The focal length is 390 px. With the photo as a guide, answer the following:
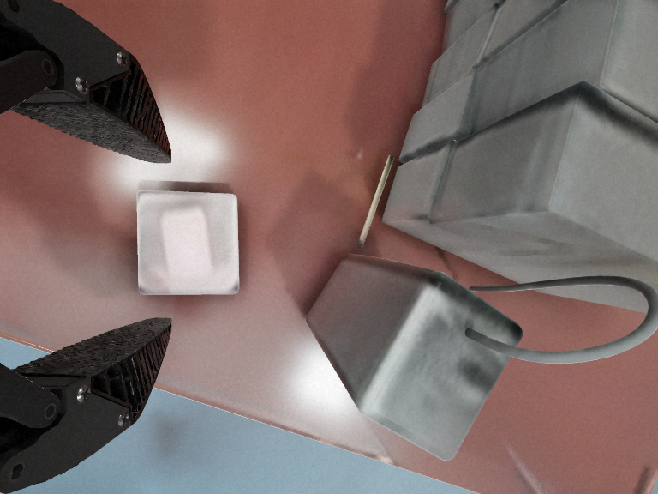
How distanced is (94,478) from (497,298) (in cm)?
107.5

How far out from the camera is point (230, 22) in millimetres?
230

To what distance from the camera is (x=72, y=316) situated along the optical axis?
0.217 m

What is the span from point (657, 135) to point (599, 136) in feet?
0.067

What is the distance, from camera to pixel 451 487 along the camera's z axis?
1101mm

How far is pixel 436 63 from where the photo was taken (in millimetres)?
247

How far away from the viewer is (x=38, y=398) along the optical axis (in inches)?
3.81

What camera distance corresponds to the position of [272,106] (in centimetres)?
23.6

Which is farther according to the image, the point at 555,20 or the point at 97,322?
the point at 97,322

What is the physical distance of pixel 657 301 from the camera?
0.102 meters

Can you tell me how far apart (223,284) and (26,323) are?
11.1 cm

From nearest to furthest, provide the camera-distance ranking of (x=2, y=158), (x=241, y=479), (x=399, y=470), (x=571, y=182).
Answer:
(x=571, y=182) < (x=2, y=158) < (x=241, y=479) < (x=399, y=470)

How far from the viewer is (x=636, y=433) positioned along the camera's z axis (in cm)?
29.2

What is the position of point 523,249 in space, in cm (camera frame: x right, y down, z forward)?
(8.2, 0.1, 16.4)

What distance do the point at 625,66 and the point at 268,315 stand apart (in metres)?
0.200

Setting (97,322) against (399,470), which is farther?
(399,470)

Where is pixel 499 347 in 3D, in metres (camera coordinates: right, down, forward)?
(0.049, 0.029, 0.111)
